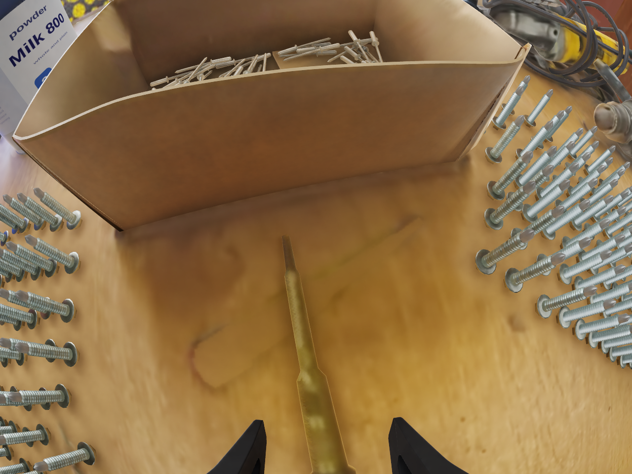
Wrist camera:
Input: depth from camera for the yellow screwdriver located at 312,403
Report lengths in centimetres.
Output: around 9.3 centimetres
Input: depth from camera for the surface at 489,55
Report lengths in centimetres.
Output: around 9.6 centimetres
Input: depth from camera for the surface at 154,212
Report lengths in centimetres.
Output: around 12.3 centimetres
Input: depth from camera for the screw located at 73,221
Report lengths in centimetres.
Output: around 12.6 centimetres
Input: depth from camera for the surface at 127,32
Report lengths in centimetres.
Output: around 13.0 centimetres
